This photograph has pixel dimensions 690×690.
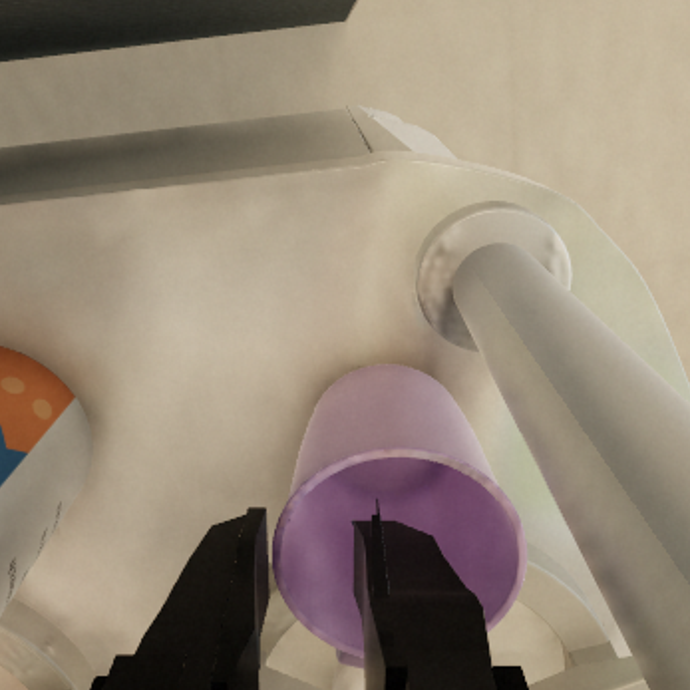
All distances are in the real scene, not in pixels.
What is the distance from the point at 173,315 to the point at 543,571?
13.3 centimetres

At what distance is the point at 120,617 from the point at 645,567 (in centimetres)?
18.8

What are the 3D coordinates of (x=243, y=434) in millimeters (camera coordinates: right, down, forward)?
(-30, 24, 177)

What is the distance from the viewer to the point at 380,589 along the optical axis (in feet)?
0.35

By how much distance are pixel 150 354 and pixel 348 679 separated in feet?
0.40

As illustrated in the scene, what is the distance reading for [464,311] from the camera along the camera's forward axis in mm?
137

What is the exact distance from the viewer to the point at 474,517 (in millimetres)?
155

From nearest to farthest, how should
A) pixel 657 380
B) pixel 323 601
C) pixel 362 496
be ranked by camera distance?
pixel 657 380 → pixel 323 601 → pixel 362 496

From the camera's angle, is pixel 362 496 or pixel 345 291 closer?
pixel 345 291

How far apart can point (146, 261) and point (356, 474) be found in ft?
0.28

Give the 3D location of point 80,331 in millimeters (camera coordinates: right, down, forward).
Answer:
(-74, -5, 161)

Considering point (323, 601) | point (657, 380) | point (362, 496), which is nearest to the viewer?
point (657, 380)

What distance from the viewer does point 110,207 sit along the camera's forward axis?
146mm

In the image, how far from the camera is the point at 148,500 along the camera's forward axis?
18.6 centimetres

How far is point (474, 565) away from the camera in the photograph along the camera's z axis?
14.7 cm

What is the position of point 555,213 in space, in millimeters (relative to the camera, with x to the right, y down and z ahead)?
(56, -36, 149)

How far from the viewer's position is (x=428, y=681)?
0.299 ft

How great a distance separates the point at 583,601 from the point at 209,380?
0.13 metres

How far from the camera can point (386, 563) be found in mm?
114

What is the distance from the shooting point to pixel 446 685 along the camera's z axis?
0.297 feet

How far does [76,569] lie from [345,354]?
113 mm
